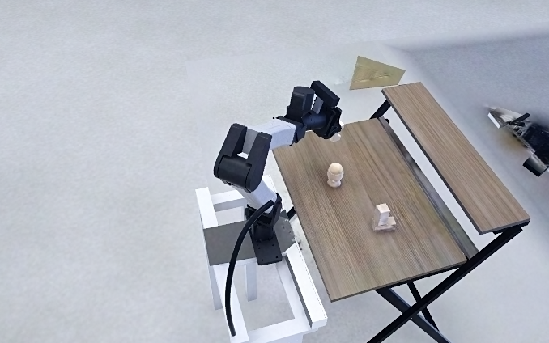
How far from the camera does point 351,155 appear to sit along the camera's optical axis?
1524mm

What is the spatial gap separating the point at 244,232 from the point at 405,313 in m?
0.71

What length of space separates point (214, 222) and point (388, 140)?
668 millimetres

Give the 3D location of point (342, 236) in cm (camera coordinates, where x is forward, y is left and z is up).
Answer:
(129.1, -19.0, -18.4)

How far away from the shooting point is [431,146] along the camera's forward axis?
136.8 cm

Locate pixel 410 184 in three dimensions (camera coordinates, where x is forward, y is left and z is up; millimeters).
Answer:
(1437, -428, -39)

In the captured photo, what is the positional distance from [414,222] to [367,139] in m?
0.37

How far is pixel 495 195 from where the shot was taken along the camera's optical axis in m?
1.23

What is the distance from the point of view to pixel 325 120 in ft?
4.20

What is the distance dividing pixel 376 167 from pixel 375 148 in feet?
0.29

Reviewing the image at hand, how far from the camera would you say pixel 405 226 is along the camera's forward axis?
4.322 feet

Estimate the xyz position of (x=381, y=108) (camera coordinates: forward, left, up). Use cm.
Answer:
(165.0, -38.6, 22.6)

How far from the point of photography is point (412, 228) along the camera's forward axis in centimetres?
131.4

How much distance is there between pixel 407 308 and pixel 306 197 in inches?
17.41

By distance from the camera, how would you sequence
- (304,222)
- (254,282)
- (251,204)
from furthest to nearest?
(254,282)
(304,222)
(251,204)

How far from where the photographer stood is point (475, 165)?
131.5 cm

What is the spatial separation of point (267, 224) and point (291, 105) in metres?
0.32

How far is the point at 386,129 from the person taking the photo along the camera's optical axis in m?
1.62

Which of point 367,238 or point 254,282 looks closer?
point 367,238

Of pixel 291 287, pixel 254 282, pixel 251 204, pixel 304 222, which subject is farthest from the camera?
pixel 254 282

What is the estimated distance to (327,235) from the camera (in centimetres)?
129.2

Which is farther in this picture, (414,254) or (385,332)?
(385,332)

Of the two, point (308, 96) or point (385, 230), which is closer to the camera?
point (308, 96)
